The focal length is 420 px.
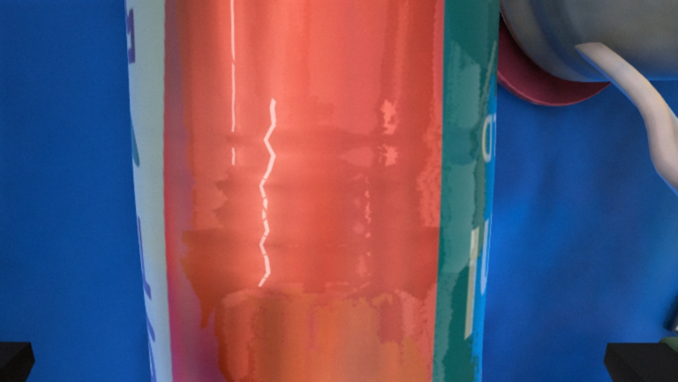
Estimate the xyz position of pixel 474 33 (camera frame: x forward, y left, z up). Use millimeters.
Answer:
(54, -17, 20)

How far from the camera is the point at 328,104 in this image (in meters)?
0.047

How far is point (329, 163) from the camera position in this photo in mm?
48

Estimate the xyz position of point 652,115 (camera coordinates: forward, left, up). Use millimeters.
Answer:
(81, -60, 14)

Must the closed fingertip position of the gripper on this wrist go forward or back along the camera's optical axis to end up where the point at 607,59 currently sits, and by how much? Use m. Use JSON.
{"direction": "forward", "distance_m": 0.027}

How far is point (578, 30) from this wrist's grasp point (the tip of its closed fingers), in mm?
96

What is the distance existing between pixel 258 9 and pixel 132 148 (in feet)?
0.102

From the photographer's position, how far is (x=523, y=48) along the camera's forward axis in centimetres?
12.4

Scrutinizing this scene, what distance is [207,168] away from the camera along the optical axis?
5.1 centimetres

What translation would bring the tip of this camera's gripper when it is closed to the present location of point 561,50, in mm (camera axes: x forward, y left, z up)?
(44, -63, 64)

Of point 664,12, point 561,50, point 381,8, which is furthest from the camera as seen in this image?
point 561,50

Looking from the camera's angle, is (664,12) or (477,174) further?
(664,12)

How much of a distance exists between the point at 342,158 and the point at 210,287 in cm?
2.4

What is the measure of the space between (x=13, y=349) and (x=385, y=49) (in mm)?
59

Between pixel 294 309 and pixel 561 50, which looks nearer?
pixel 294 309

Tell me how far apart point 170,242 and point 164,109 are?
0.017 m

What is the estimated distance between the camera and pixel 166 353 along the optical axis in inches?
2.46

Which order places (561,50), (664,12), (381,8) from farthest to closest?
(561,50) > (664,12) > (381,8)

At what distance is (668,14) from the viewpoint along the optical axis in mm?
85

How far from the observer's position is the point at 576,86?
143 millimetres

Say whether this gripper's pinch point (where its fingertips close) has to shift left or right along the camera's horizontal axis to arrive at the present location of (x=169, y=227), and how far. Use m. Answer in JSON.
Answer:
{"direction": "left", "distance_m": 0.020}

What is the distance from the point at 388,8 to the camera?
0.047 metres

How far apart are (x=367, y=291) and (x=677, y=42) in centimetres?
8.9

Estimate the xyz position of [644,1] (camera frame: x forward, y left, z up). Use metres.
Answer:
(0.087, -0.063, 0.039)

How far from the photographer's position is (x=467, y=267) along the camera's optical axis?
61mm
